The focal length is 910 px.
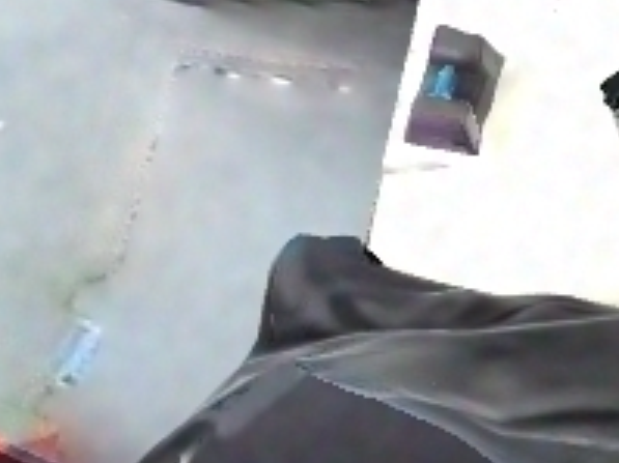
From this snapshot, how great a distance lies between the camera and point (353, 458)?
2.479 feet

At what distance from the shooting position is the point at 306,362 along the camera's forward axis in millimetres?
789

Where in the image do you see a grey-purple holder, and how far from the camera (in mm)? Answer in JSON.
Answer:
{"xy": [474, 79], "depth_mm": 1002}

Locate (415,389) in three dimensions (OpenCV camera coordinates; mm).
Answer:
(76, 121, 751)

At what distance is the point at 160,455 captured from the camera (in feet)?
3.075

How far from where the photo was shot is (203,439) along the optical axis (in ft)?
2.825

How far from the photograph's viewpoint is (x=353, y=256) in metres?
1.009

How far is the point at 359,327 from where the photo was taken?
0.924m

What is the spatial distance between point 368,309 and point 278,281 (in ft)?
0.350

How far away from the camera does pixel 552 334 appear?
0.796 metres

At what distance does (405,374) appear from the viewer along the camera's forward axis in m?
0.758

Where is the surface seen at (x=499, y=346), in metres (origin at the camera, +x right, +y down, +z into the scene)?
(0.146, 0.090, 0.792)
